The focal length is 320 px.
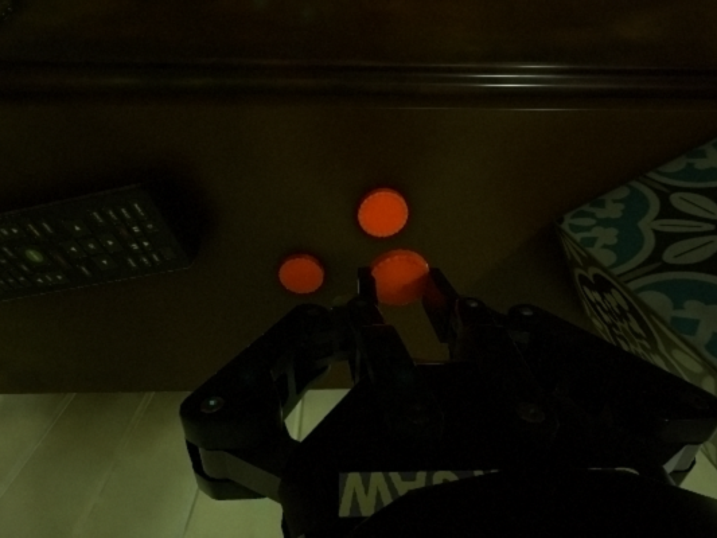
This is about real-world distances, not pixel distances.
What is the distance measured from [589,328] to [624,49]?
0.21 m

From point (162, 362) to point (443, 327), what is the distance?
27.6 cm

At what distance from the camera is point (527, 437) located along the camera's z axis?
6.8 cm

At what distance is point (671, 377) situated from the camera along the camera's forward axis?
90 mm

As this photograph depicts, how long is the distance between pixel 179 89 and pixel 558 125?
0.687 feet

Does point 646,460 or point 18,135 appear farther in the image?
point 18,135

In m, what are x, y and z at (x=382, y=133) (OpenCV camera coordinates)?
(0.014, -0.077, 0.183)

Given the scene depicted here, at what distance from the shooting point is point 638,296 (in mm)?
156

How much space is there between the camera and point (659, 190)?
0.616 ft

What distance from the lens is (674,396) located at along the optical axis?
8.3 centimetres

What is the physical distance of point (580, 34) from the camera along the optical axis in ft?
0.57

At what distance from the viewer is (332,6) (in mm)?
170

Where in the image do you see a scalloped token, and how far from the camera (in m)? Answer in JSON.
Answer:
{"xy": [393, 209], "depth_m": 0.204}

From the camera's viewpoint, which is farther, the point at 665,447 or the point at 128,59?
the point at 128,59

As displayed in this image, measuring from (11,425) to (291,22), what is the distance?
44.8 centimetres

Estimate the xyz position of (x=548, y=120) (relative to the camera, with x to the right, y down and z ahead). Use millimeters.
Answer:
(106, -84, 182)

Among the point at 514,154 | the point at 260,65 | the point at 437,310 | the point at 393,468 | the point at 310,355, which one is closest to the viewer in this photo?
the point at 393,468

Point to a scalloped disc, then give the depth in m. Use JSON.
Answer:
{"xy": [397, 273], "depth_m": 0.161}

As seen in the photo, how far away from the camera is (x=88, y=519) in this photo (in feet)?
0.85
